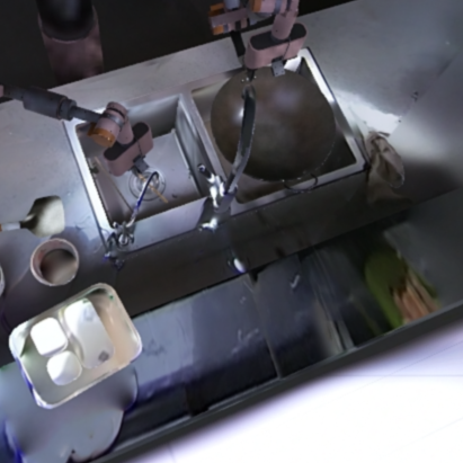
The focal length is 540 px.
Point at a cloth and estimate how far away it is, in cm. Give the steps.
Location: (389, 169)
Endpoints: (366, 138), (403, 181)
Apparent span = √((403 - 366)² + (181 - 138)²) = 57 px
True span ≈ 15.4 cm
Depth = focal length · true span / apparent span = 540 · 15.4 / 57 = 145.9 cm
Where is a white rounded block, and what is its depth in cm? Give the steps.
Location: (51, 329)
Endpoints: (35, 344), (62, 330)
Apparent span = √((62 - 35)² + (344 - 330)²) = 30 px
True span ≈ 6.1 cm
Depth = focal length · true span / apparent span = 540 · 6.1 / 30 = 109.8 cm
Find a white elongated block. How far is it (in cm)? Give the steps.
Location: (89, 339)
Endpoints: (71, 303), (101, 363)
Apparent span = √((101 - 71)² + (363 - 303)²) = 67 px
True span ≈ 14.2 cm
Depth = focal length · true span / apparent span = 540 · 14.2 / 67 = 114.4 cm
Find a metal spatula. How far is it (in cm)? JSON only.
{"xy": [45, 211], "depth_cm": 133.4}
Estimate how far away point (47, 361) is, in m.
1.13
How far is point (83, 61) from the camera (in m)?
1.70
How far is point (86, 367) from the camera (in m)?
1.10
